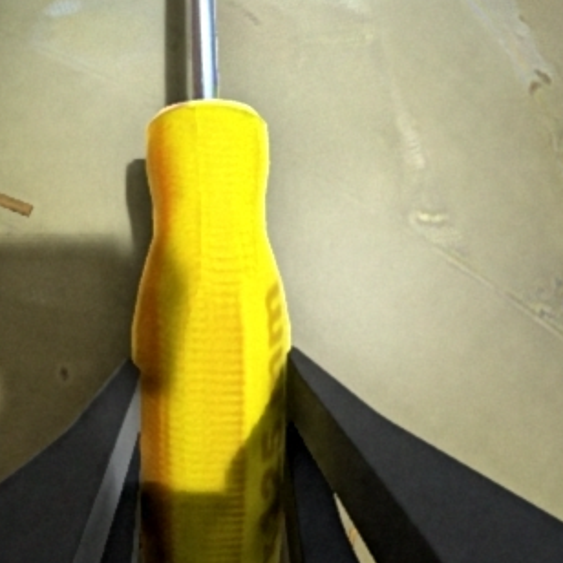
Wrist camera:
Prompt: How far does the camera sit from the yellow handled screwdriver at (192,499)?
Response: Around 7.9 cm

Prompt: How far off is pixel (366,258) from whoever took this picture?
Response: Around 12.9 cm

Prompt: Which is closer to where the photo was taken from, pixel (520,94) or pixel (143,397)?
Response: Pixel (143,397)

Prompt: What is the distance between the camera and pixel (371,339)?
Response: Around 12.8 cm

